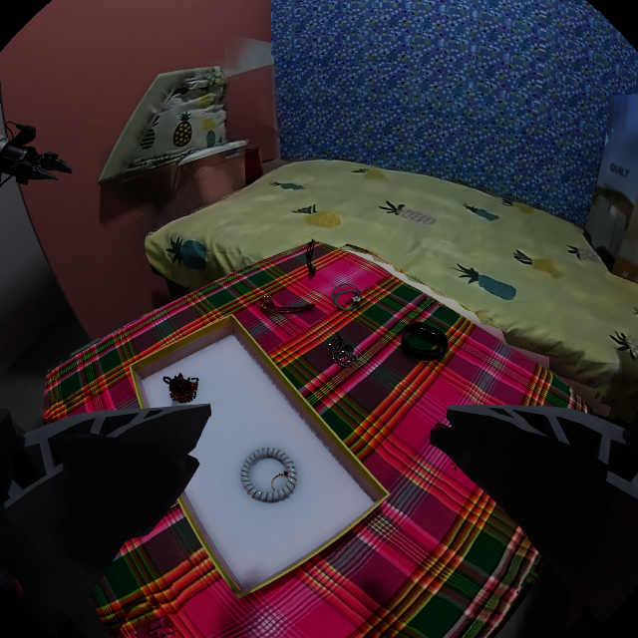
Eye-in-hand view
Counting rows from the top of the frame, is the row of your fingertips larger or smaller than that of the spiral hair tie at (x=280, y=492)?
smaller
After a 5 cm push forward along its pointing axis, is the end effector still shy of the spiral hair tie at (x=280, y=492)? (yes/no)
yes
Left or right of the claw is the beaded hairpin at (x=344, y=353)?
right
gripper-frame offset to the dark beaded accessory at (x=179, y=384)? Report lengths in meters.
left: 0.163, down: 0.059, forward: 0.210
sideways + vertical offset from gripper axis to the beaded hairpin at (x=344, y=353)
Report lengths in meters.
right: 0.031, down: 0.032
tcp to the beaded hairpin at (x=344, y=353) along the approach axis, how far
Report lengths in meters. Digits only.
0.275
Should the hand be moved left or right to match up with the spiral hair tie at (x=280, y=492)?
left
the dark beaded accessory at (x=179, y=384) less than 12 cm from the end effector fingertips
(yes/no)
no
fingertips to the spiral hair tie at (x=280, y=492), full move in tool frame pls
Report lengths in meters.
left: 0.036, down: 0.131, forward: 0.124
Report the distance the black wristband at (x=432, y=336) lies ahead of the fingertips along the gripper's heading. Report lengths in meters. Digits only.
0.287
